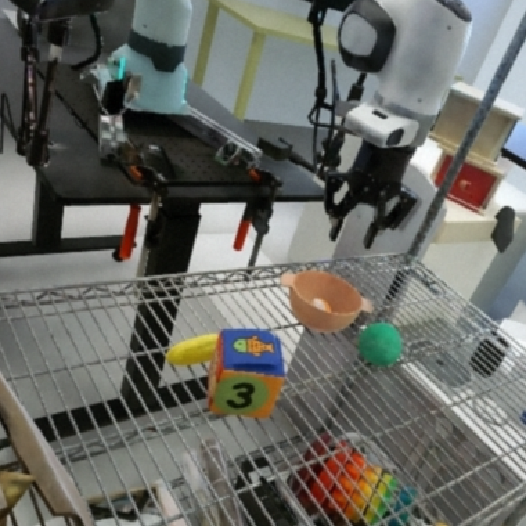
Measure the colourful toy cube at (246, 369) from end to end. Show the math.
Physical size ≈ 10.5 cm
Edges: (242, 415), (251, 329)
Size in the image = √((251 − 242)² + (415 − 329)²) = 86 px
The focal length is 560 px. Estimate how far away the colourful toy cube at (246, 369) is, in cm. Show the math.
Depth = focal length × physical size ÷ size in the image = 560 × 10.5 ÷ 86 = 68.4 cm
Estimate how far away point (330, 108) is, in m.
0.817
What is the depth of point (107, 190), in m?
0.962
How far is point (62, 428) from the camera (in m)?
1.344
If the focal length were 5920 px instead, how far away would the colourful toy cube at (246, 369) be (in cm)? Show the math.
Depth = focal length × physical size ÷ size in the image = 5920 × 10.5 ÷ 86 = 722.8 cm
